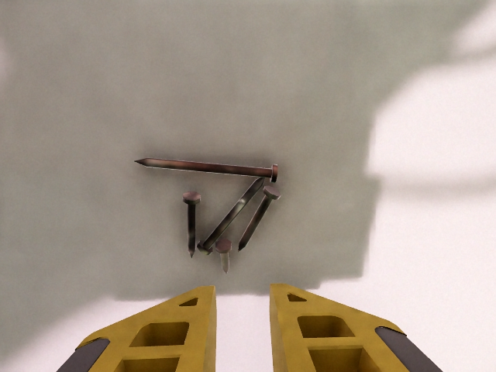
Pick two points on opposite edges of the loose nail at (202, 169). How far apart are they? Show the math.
Physical span ≈ 4.1 cm
Edge pixels: (145, 166), (277, 173)
Apparent span = √((277 - 145)² + (173 - 166)²) = 132 px
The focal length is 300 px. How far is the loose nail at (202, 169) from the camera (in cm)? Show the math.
Distance from the camera = focal length · physical span / apparent span = 300 · 4.1 / 132 = 9.3 cm
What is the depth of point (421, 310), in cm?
12.8
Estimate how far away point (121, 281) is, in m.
0.111
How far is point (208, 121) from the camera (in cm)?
9.0
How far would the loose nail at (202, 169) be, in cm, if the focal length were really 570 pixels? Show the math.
Distance from the camera = focal length · physical span / apparent span = 570 · 4.1 / 132 = 17.7 cm
